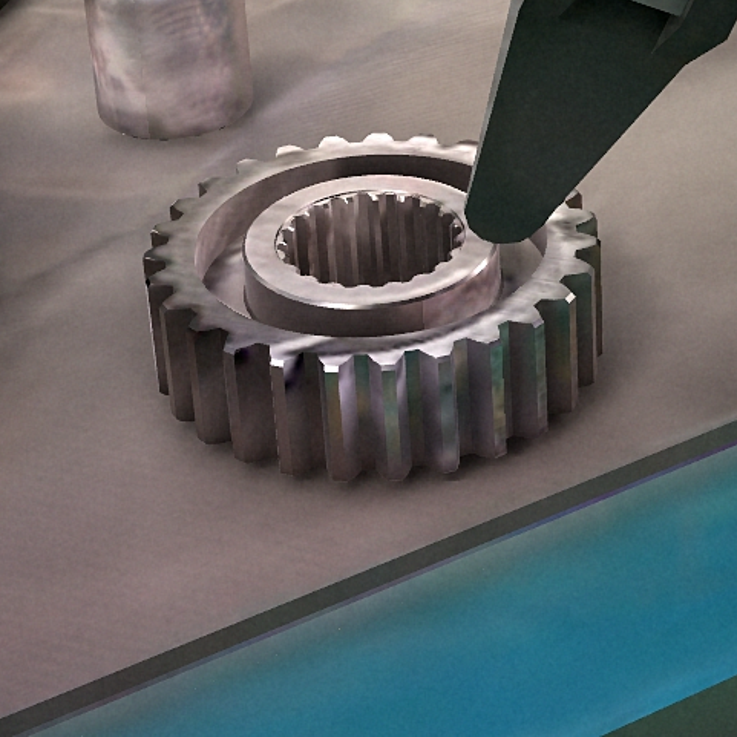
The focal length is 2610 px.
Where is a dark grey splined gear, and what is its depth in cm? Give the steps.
Position in the image: (322, 311)
Edges: (150, 328), (601, 287)
Apparent span = √((601 − 150)² + (328 − 287)²) = 453 px
True span ≈ 5.5 cm
Distance = focal length × true span / apparent span = 2610 × 5.5 / 453 = 31.7 cm
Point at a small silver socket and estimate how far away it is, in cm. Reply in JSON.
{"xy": [186, 19], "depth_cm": 38.1}
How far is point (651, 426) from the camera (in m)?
0.316
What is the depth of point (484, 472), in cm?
31.1
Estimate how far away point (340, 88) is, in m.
0.401
